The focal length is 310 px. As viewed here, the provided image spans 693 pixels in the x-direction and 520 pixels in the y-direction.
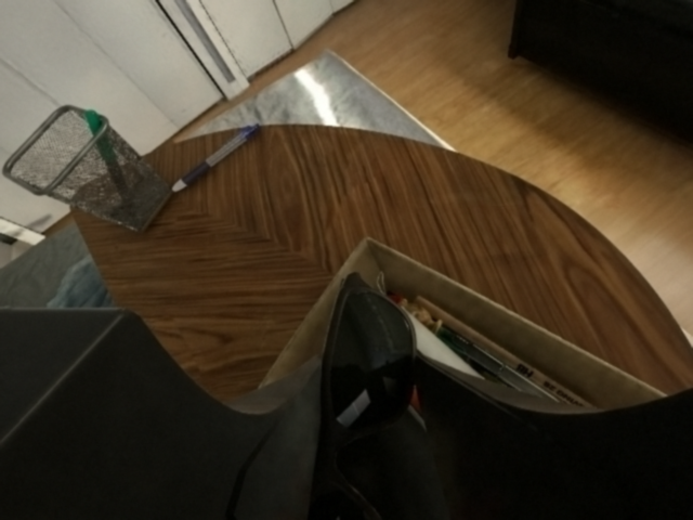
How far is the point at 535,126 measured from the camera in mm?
1410

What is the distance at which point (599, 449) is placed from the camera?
39mm

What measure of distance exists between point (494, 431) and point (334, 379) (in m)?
0.061

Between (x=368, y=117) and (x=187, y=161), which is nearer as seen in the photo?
(x=187, y=161)

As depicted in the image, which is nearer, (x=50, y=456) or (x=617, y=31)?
(x=50, y=456)

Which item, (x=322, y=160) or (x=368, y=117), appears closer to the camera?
(x=322, y=160)

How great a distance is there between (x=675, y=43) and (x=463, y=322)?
150.6 cm

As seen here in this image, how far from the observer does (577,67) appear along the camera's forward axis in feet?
4.427

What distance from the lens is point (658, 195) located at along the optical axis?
3.801 feet

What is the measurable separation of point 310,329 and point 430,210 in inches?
7.25

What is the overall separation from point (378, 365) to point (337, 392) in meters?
0.019

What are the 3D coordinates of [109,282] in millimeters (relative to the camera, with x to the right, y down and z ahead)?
(-287, 27, 372)

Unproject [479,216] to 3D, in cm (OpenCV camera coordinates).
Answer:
(12.6, -4.2, 29.2)

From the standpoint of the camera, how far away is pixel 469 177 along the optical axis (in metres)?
0.309

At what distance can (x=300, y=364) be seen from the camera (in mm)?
197

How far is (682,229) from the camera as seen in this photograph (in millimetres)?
1095

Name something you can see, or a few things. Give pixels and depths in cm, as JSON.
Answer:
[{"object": "mesh pen cup", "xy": [148, 209], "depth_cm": 38.0}, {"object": "black sunglasses", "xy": [375, 356], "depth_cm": 12.0}]

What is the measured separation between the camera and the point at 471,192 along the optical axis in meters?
0.303
